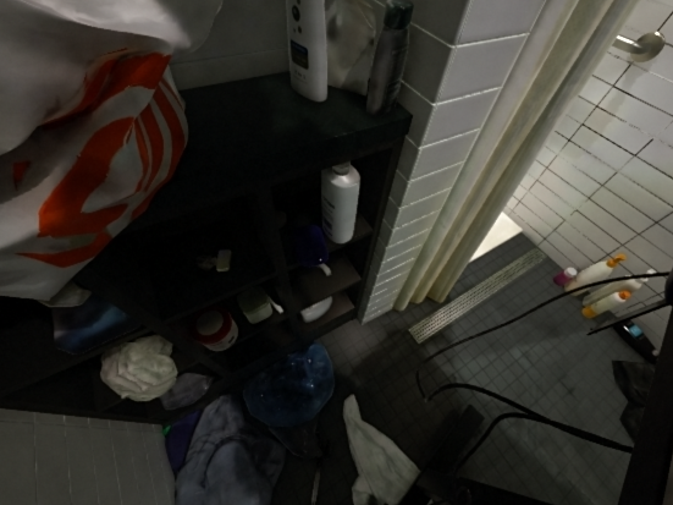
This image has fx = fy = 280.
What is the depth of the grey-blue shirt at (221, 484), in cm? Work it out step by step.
Real size: about 28.9 cm
Edge pixels: (177, 477), (272, 492)
Size in pixels = sqrt((272 - 177)^2 + (492 - 477)^2) = 96 px
Distance = focal length * real size / size in pixels = 280 * 28.9 / 96 = 84.3 cm
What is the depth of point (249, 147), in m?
0.383
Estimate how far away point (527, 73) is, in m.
0.441
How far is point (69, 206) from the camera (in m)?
0.220
